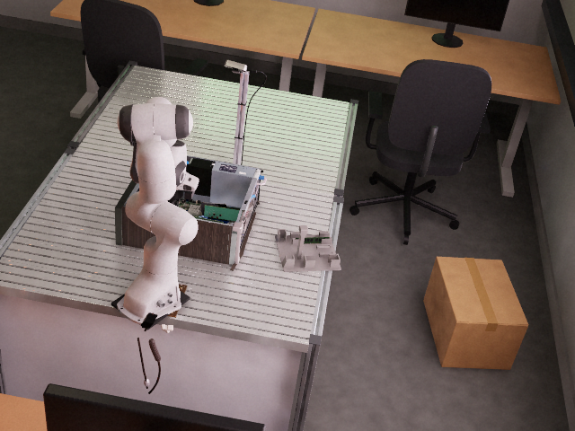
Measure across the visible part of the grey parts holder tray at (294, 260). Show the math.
Physical span ≈ 22.1 cm
Edges: (277, 249), (334, 247)
Apparent span = √((334 - 277)² + (249 - 247)²) = 57 px
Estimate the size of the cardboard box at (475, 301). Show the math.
Physical span ≈ 54.4 cm
Edges: (473, 368), (477, 258)
Apparent span = √((477 - 473)² + (368 - 258)²) = 110 px
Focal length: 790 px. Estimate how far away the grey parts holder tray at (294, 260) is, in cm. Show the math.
Distance from the camera = focal length × physical span / apparent span = 790 × 22.1 / 57 = 306.3 cm
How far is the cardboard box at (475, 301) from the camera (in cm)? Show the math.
Distance from the camera = focal length × physical span / apparent span = 790 × 54.4 / 110 = 390.7 cm
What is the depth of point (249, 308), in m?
2.72
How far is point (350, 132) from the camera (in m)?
3.77
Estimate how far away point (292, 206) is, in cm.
322.8
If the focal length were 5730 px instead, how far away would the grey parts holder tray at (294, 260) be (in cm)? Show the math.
Distance from the camera = focal length × physical span / apparent span = 5730 × 22.1 / 57 = 2221.6 cm
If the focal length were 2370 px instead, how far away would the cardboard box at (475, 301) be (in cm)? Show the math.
Distance from the camera = focal length × physical span / apparent span = 2370 × 54.4 / 110 = 1172.1 cm
